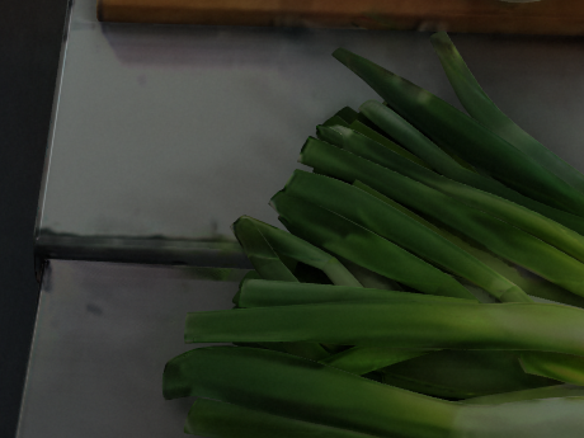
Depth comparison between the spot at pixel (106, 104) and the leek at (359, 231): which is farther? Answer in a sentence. The spot at pixel (106, 104) is the more distant one.
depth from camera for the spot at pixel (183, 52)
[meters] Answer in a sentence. I'd estimate 1.67 m.
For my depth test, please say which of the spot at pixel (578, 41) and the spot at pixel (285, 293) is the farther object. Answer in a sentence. It's the spot at pixel (578, 41).
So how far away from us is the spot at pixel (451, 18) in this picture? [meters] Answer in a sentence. The spot at pixel (451, 18) sits about 1.68 m away.
